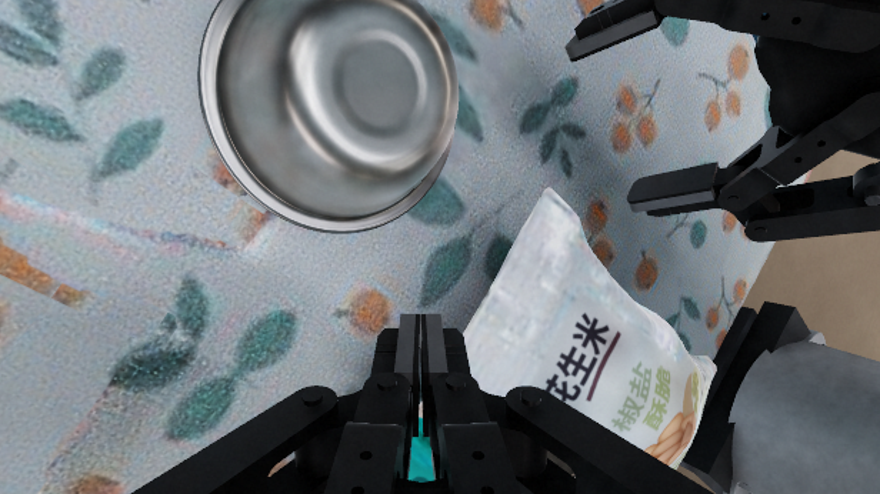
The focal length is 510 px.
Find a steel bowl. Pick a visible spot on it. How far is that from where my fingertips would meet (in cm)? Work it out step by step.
Where the fingertips would meet: at (420, 348), depth: about 16.9 cm
Steel bowl: at (359, 76), depth: about 20.7 cm
Forward = object depth - fingertip depth = 20.7 - 16.9 = 3.8 cm
Right of the fingertips: about -2.5 cm
Down from the fingertips: about -10.5 cm
Straight-line distance = sqrt(forward^2 + right^2 + down^2) = sqrt(3.8^2 + (-2.5)^2 + (-10.5)^2) = 11.4 cm
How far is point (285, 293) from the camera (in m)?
0.250
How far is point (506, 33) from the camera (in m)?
0.291
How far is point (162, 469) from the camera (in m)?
0.234
